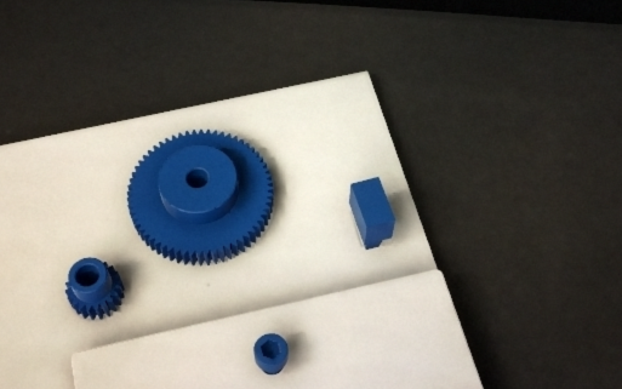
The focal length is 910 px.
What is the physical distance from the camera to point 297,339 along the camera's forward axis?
13.79 inches

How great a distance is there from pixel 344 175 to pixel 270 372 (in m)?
0.101

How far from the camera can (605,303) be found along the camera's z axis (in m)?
0.381

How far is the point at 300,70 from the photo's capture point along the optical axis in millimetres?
439

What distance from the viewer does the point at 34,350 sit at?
36.1 cm

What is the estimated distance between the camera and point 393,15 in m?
0.456

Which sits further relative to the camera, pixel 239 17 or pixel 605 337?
pixel 239 17

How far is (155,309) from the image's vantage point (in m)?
0.370

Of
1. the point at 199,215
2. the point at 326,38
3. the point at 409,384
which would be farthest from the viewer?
the point at 326,38

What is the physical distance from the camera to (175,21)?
453mm

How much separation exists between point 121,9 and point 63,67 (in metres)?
0.044

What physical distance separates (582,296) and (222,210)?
0.508ft

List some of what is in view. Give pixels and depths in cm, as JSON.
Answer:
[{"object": "small blue gear", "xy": [85, 292], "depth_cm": 35.2}, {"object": "small blue bolt", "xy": [274, 354], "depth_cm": 33.6}, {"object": "large blue gear", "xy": [205, 216], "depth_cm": 37.3}]

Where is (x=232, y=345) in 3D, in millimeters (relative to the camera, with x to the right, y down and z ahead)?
(-30, 59, 349)

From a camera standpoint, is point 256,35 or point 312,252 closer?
point 312,252

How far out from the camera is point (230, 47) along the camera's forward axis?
0.445m

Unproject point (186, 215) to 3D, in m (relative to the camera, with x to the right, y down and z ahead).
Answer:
(-0.051, 0.008, 0.372)

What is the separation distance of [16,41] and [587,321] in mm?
298
